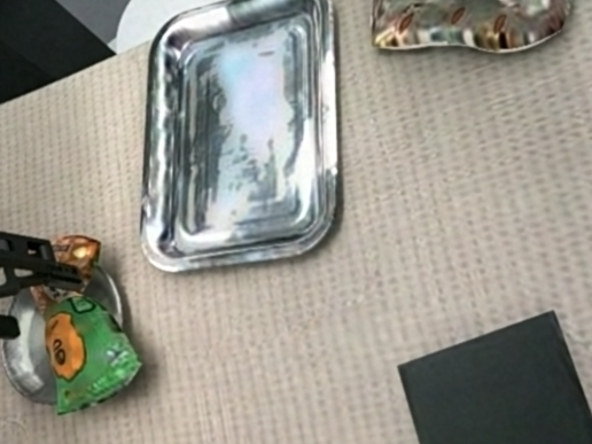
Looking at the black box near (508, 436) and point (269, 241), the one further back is point (269, 241).
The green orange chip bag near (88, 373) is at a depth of 0.518 m.
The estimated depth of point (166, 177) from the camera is 0.610 m.
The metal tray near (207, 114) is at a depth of 0.618 m.
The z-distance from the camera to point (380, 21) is 0.547 m.
